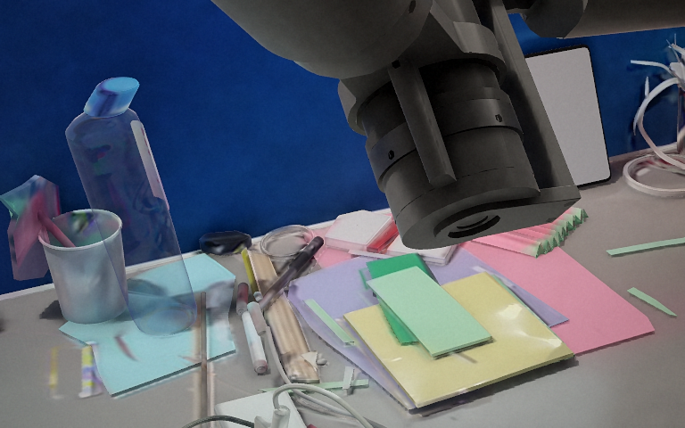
What distance is the light green paper strip at (441, 314) from the camera at? (in cm) Use a full sentence. The light green paper strip at (441, 314) is at a depth of 101.1 cm.
I'd like the distance from the camera to the yellow paper pack at (522, 341). (in cm) Use a full sentence. The distance between the camera and the yellow paper pack at (522, 341) comes out to 97.7 cm.
Which is more close to camera, the light blue paper sheet at (118, 366) or point (381, 74)? Use a full sentence. Comparing the light blue paper sheet at (118, 366) with point (381, 74), the nearer to the camera is point (381, 74).
